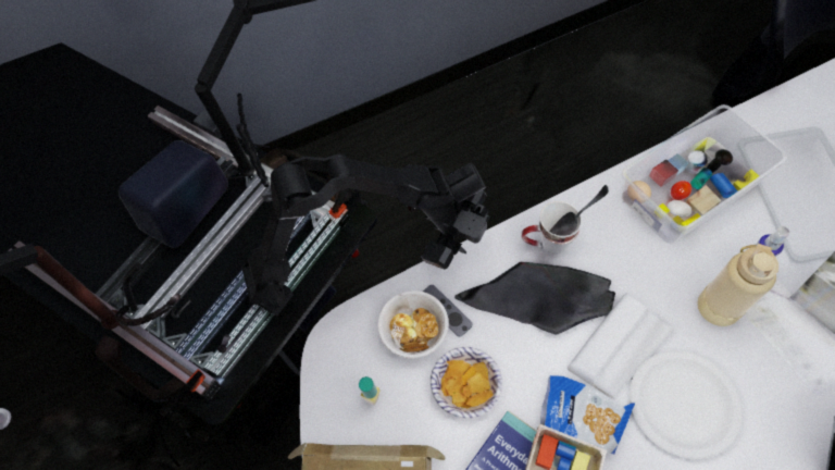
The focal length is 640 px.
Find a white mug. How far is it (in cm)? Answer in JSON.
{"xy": [551, 244], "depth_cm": 143.5}
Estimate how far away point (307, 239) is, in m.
1.438
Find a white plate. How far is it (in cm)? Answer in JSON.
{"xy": [674, 412], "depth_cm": 133.4}
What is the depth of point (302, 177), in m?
1.053
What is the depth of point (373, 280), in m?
2.357
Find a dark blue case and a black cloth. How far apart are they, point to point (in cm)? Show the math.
Dark blue case: at (190, 171), depth: about 138.4 cm
Black cloth: at (572, 295), depth: about 145.1 cm
Offset in the image plane: about 88.2 cm
Depth offset = 145.1 - 138.4 = 6.7 cm
Straight-line distance = sqrt(offset in the image plane^2 + depth offset^2) = sqrt(88.2^2 + 6.7^2) = 88.5 cm
